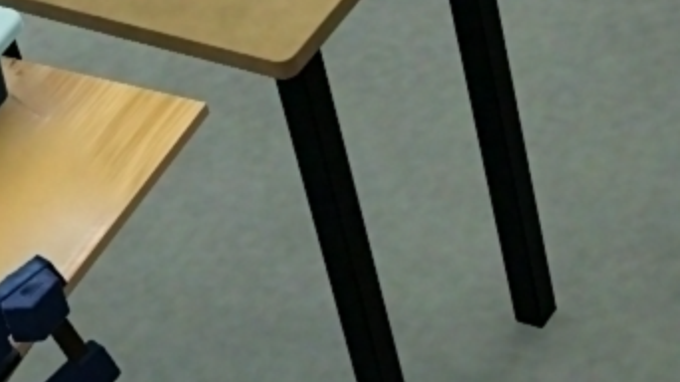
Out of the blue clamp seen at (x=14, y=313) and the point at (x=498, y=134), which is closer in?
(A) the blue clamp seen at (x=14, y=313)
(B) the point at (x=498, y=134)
A
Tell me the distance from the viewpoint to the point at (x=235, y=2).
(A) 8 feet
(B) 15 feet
A
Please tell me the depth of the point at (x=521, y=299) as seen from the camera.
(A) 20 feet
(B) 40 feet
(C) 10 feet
C
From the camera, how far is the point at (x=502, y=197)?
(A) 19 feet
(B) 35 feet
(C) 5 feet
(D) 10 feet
D
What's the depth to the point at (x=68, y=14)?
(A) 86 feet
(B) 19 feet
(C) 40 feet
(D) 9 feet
D
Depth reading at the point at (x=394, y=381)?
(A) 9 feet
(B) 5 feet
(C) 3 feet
A
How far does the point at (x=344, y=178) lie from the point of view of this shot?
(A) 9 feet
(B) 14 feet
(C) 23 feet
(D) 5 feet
A
